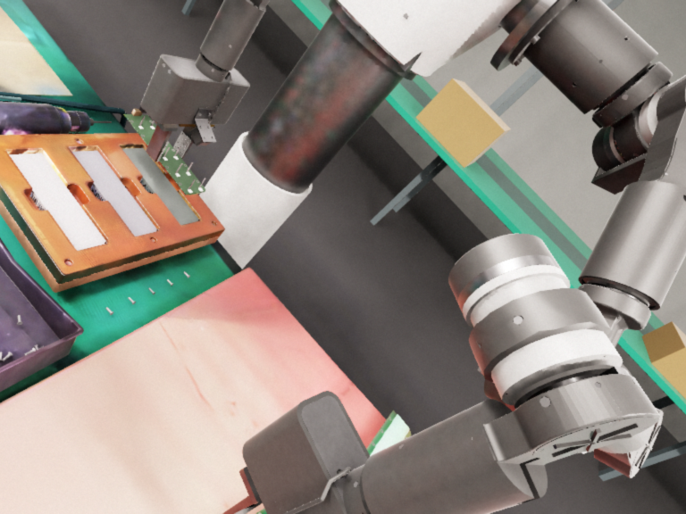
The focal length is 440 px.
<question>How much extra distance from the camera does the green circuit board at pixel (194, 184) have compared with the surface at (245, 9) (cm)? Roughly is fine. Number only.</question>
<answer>13</answer>
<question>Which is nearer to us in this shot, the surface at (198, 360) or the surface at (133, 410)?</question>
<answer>surface at (133, 410)</answer>
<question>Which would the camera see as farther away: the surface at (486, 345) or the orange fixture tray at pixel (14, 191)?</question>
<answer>orange fixture tray at pixel (14, 191)</answer>
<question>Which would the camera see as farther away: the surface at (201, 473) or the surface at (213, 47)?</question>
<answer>surface at (213, 47)</answer>
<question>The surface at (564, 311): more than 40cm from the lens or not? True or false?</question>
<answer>False.</answer>
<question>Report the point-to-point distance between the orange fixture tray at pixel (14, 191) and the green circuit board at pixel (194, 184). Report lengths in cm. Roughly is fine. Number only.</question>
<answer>23</answer>
